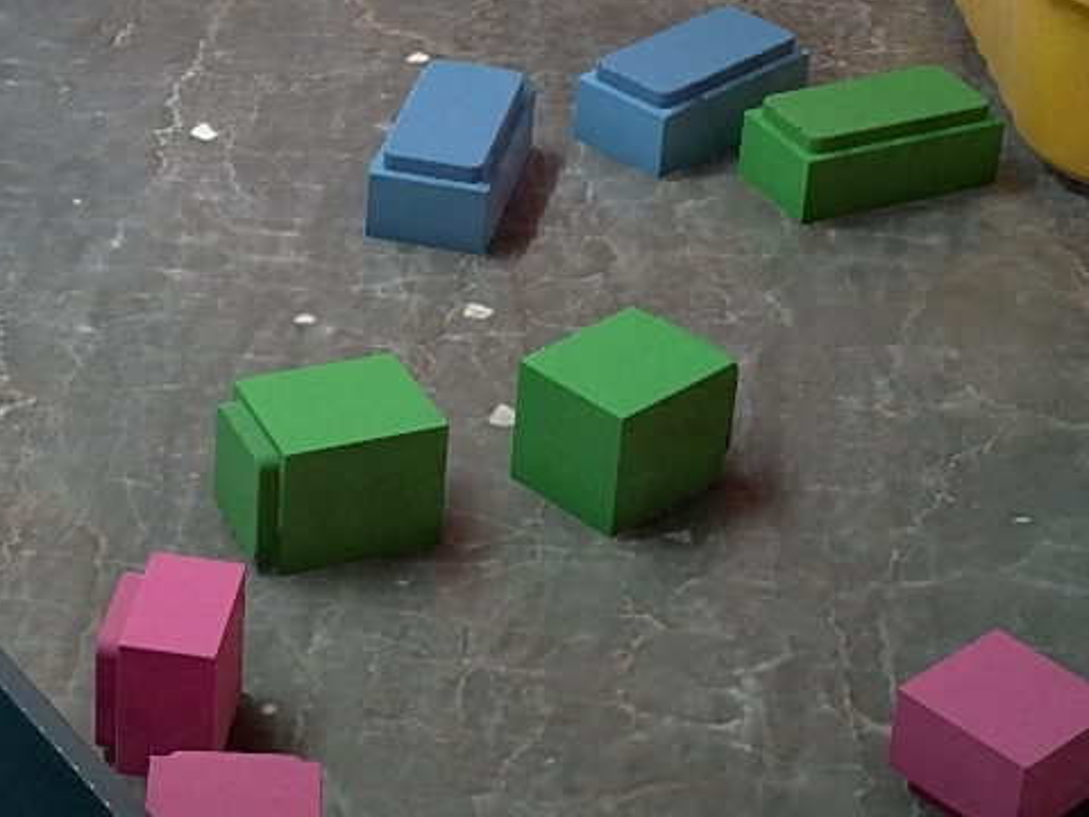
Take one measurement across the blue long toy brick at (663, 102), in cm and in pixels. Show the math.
Real size: about 6.8 cm
Opposite edges: (581, 141), (793, 42)
Size in pixels = sqrt((793 - 581)^2 + (141 - 42)^2) = 234 px
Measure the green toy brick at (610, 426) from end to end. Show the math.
Real size: about 5.8 cm
Opposite edges: (510, 476), (737, 363)
Size in pixels = sqrt((737 - 510)^2 + (476 - 363)^2) = 254 px
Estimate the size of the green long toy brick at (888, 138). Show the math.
Real size: about 7.2 cm
Opposite edges: (737, 169), (997, 117)
Size in pixels = sqrt((997 - 737)^2 + (169 - 117)^2) = 265 px
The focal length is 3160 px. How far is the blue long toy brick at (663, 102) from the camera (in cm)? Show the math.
Depth = focal length * real size / size in pixels = 3160 * 6.8 / 234 = 91.8 cm
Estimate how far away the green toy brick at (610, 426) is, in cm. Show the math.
Depth = focal length * real size / size in pixels = 3160 * 5.8 / 254 = 72.2 cm
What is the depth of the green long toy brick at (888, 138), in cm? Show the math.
Depth = focal length * real size / size in pixels = 3160 * 7.2 / 265 = 85.9 cm
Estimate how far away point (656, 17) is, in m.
0.951
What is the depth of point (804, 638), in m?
0.675
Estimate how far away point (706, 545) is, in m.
0.704
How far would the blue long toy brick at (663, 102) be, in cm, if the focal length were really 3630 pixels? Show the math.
Depth = focal length * real size / size in pixels = 3630 * 6.8 / 234 = 105.5 cm
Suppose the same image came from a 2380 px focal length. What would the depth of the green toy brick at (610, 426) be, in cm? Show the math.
Depth = focal length * real size / size in pixels = 2380 * 5.8 / 254 = 54.3 cm
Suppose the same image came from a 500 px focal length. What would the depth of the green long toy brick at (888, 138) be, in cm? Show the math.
Depth = focal length * real size / size in pixels = 500 * 7.2 / 265 = 13.6 cm
